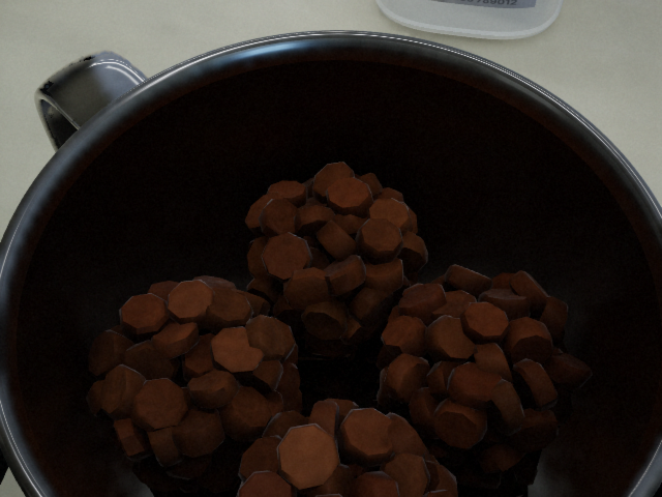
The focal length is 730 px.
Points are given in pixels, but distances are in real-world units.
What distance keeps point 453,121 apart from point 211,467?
0.07m

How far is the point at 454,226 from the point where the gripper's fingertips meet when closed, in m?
0.03

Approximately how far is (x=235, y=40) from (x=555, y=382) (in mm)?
163

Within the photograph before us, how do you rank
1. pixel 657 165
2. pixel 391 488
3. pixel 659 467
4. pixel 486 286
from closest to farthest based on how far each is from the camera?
pixel 659 467
pixel 391 488
pixel 486 286
pixel 657 165

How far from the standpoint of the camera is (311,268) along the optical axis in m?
0.11

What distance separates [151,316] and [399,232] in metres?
0.04

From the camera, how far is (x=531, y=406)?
0.10m

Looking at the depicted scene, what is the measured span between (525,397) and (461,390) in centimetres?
1.1

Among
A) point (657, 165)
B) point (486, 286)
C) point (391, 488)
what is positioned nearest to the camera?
point (391, 488)

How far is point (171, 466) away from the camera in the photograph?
0.11 m

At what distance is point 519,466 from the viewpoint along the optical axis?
0.12 m

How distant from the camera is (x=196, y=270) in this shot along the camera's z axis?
14.0 centimetres

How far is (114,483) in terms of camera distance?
11.7cm

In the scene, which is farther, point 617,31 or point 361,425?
point 617,31

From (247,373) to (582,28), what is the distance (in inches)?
7.08

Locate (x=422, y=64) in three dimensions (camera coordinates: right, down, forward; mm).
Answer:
(14, -28, 111)

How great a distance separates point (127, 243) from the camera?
11.8 cm

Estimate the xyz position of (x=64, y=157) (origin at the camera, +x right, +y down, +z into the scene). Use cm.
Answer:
(-3.5, -1.2, 9.8)

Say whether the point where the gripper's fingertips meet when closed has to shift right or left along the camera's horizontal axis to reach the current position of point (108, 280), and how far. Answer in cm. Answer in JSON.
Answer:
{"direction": "left", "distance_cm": 3.4}

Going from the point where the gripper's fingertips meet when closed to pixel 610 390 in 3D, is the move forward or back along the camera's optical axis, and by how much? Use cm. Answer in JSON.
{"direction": "back", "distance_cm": 2.1}

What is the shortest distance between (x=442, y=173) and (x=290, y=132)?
2.7cm

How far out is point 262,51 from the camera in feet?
0.36

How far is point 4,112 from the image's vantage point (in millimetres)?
214

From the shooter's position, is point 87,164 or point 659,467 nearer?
point 659,467

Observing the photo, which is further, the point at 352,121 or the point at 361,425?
the point at 352,121

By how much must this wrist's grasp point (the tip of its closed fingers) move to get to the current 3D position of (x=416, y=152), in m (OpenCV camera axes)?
(0.016, -0.031, 0.003)

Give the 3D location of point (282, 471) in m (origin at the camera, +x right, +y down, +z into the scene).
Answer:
(-0.006, 0.028, 0.093)
